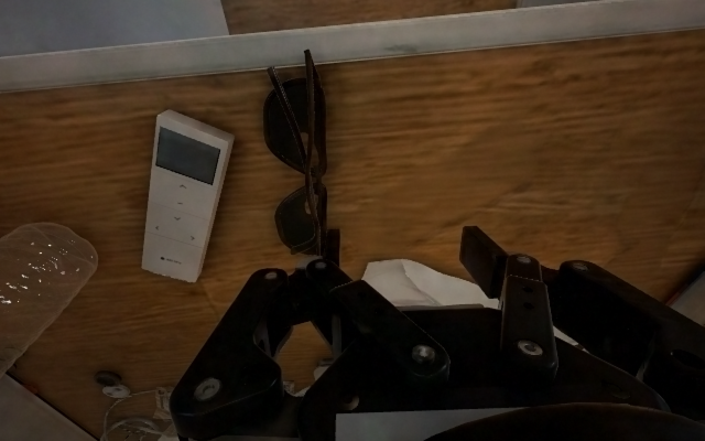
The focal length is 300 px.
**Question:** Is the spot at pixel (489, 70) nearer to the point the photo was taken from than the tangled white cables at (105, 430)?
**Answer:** Yes

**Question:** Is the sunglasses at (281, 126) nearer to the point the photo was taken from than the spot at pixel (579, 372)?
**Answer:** No

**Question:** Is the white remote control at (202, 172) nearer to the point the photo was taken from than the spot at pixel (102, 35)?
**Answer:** Yes

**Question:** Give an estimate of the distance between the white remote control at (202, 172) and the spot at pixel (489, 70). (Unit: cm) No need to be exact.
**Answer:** 19 cm

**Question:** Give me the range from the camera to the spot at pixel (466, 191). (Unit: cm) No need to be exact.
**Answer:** 22 cm

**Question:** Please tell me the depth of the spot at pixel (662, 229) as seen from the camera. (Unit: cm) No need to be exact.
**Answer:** 25 cm

